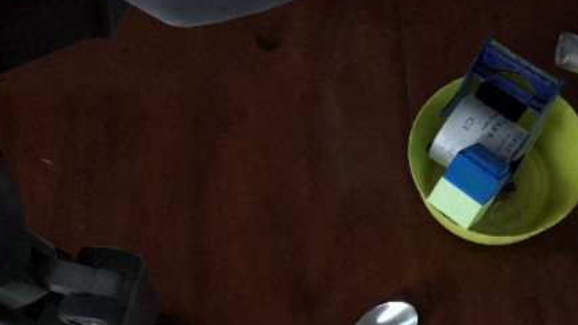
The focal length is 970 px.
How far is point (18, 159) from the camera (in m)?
0.677
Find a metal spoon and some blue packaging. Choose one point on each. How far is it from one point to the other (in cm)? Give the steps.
Metal spoon: at (386, 321), depth: about 64.2 cm
Blue packaging: at (498, 106), depth: about 64.9 cm
Difference in the image plane: about 16.1 cm
Depth difference = 64.9 - 64.2 = 0.7 cm
Total distance = sqrt(difference in the image plane^2 + depth difference^2) = sqrt(16.1^2 + 0.7^2) = 16.1 cm
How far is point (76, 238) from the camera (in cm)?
66.0
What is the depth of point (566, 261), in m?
0.666
